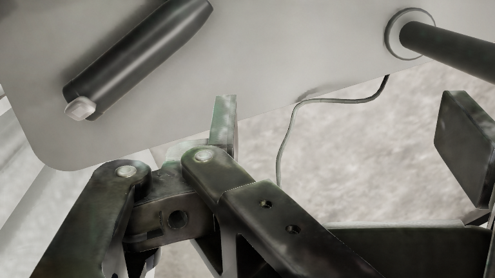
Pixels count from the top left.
Operator: How far does the black cylinder located at (153,49) sit from the gripper fingertips?
1. 27.1 centimetres
2. 15.3 centimetres
Robot: 1. 27.1 centimetres
Operator: Tell me how to nudge the arm so it's aiming right at the spot at (30,126).
1. right: 23.4 centimetres, then down: 13.9 centimetres
2. right: 23.4 centimetres, then up: 13.9 centimetres
3. left: 23.4 centimetres, then up: 13.9 centimetres
4. left: 23.4 centimetres, then down: 13.9 centimetres
Robot: 4. left: 23.4 centimetres, then down: 13.9 centimetres
Operator: In 3D, how far are the fingertips from the spot at (475,24)?
1. 39.0 centimetres
2. 64.3 centimetres
Robot: 1. 39.0 centimetres
Operator: Robot, is the spot at (2,0) under 20 centimetres from your finger tips?
1. No
2. Yes
Robot: 1. No
Operator: Would moving the gripper 57 centimetres in its pointing direction leave it still before the spot at (30,126)?
1. No
2. Yes
Robot: 1. No
